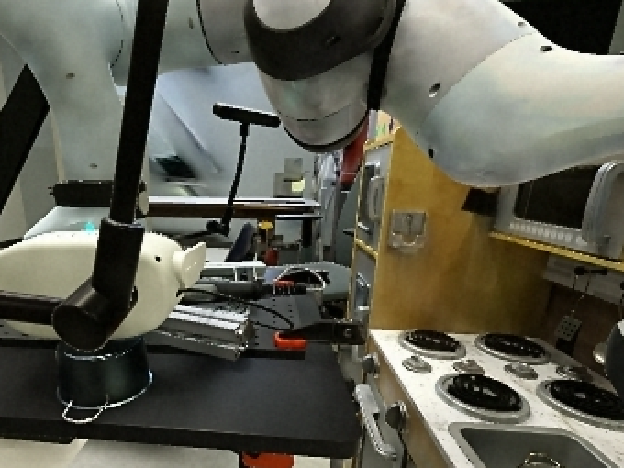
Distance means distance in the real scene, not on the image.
point 125,290 distance from point 340,391: 0.259 metres.
point 125,290 distance from viewpoint: 0.194 metres.
point 85,463 behind point 417,384 (depth): 0.300 metres.
closer to camera (point 373,311 vs point 193,63): Point 193,63.
point 314,129 z-depth: 0.413 metres.
